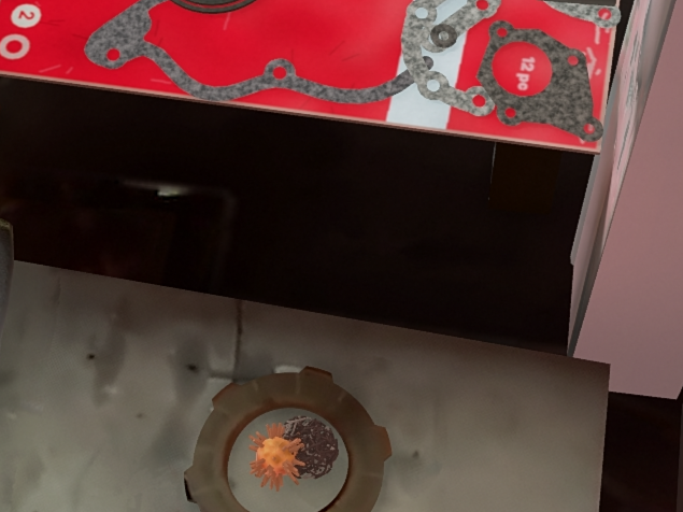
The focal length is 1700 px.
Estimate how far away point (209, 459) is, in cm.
82.5
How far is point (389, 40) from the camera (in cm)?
81.4
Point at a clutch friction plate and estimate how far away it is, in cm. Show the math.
Pixel: (240, 408)
Edge pixels: (199, 435), (379, 492)
Apparent size = sqrt((379 - 199)^2 + (492 - 435)^2) = 189 px
True size ≈ 9.2 cm
Depth = focal length * true size / apparent size = 1700 * 9.2 / 189 = 82.8 cm
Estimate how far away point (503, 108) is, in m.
0.79
